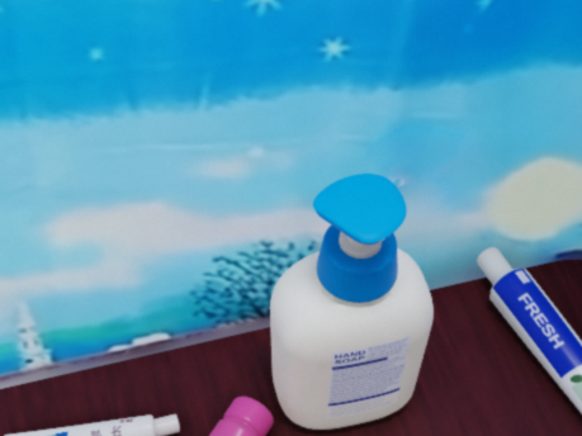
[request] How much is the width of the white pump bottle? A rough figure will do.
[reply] Around 0.09 meters
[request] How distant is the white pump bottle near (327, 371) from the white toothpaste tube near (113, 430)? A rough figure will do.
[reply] Around 0.14 meters
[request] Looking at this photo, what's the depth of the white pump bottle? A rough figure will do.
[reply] Around 0.59 meters
